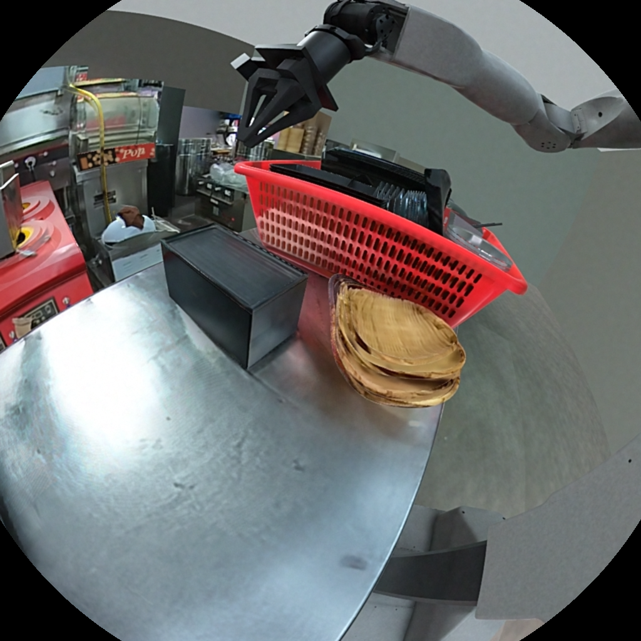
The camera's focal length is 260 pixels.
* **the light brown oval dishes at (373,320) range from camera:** 35.7 centimetres
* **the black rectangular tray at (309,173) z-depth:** 44.6 centimetres
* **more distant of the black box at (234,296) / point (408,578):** point (408,578)
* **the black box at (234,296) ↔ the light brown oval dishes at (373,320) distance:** 20.0 centimetres
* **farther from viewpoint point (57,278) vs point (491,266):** point (57,278)
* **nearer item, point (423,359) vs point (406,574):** point (423,359)
